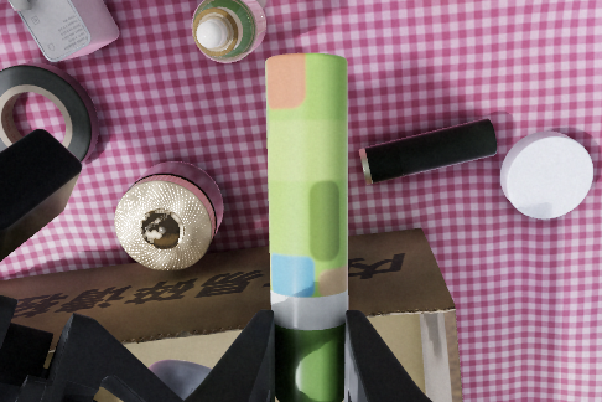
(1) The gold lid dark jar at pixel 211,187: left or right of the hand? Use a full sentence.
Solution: Relative to the end effector, the gold lid dark jar at pixel 211,187 falls on the left.
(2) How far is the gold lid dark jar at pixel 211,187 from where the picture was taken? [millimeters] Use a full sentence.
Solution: The camera's distance to the gold lid dark jar at pixel 211,187 comes out to 342 mm.
